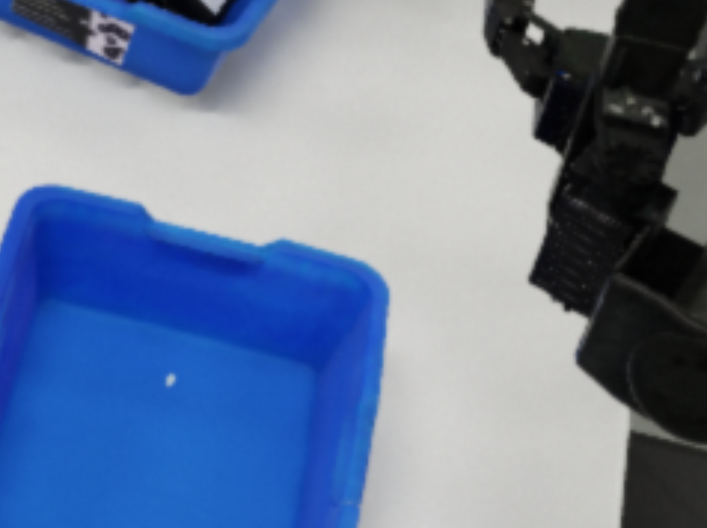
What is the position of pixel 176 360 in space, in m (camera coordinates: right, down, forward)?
(-0.112, 0.061, 1.663)

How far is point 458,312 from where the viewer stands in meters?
1.761

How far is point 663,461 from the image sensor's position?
2.200 meters

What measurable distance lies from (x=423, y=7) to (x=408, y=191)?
212mm

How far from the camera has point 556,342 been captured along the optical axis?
1.763 meters

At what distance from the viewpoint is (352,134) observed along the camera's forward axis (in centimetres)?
186.7

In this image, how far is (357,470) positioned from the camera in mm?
1541

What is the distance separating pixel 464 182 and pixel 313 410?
27.4 cm

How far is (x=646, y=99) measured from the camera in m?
1.413

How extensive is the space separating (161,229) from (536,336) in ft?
0.910

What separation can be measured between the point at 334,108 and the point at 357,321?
0.280 m

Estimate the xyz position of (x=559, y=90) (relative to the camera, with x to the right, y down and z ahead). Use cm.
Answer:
(11.4, -9.6, 146.9)

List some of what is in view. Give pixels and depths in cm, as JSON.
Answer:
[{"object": "blue bin", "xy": [114, 464], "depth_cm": 158.7}]

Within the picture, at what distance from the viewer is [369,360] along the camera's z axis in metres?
1.594

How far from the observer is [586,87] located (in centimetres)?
145.6
